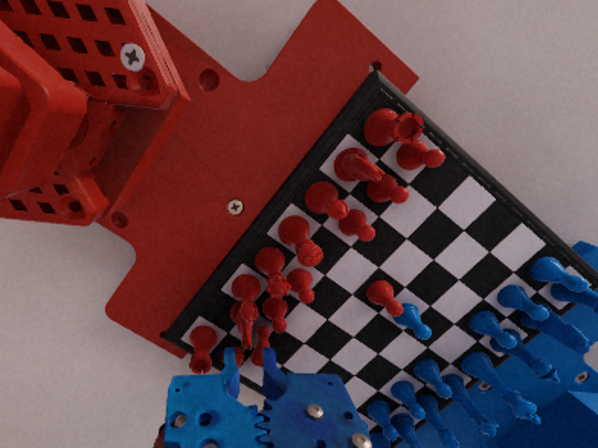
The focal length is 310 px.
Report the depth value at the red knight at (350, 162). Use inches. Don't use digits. Six inches.
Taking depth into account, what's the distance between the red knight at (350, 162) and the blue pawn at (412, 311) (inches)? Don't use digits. Four inches.
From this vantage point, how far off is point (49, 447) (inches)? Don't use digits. Eight inches.
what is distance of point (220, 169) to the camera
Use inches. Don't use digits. Six inches.
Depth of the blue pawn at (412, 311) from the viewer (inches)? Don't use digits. Eight inches.
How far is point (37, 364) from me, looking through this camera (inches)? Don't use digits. Seven inches.
